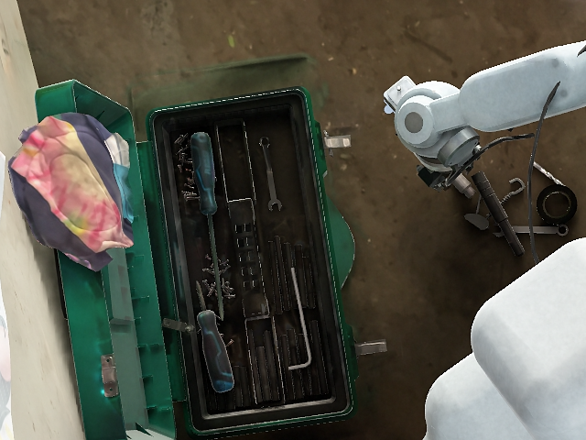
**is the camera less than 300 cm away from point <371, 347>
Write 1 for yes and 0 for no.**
1

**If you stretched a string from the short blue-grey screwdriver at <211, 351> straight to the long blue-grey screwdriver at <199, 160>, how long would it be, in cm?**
26 cm

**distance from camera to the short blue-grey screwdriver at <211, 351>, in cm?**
213 cm

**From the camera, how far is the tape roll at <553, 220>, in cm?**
225 cm

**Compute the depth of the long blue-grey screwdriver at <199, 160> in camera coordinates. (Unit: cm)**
217 cm

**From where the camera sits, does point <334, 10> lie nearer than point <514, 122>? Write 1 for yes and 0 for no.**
0

